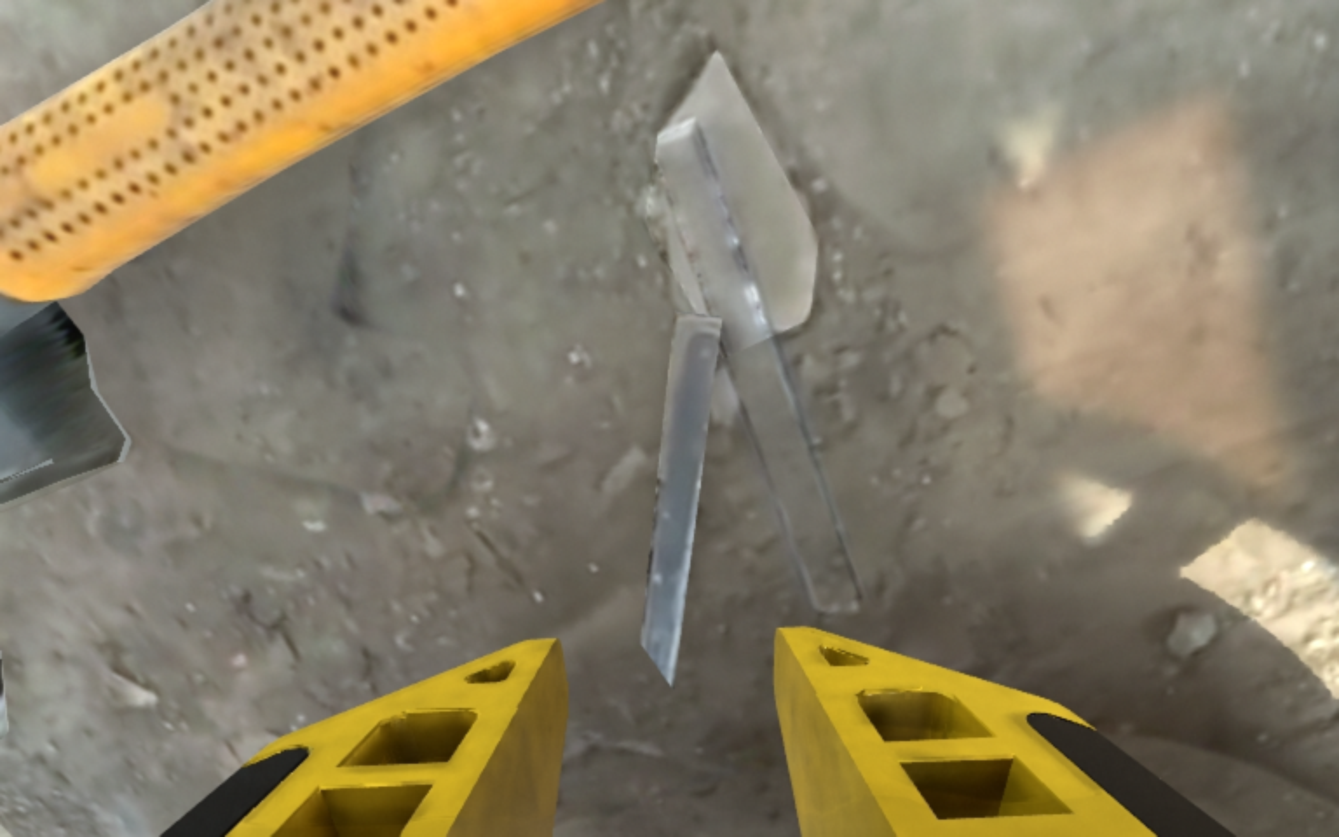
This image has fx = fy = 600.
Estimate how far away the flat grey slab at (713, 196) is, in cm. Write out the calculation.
Physical size ≈ 5.5 cm
Edges: (669, 114), (785, 329)
Size in pixels = √((785 - 669)² + (329 - 114)²) = 244 px
Depth = focal length · physical size / size in pixels = 600 · 5.5 / 244 = 13.5 cm
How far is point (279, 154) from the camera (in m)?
0.121
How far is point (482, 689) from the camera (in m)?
0.074
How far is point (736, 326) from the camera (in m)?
0.146
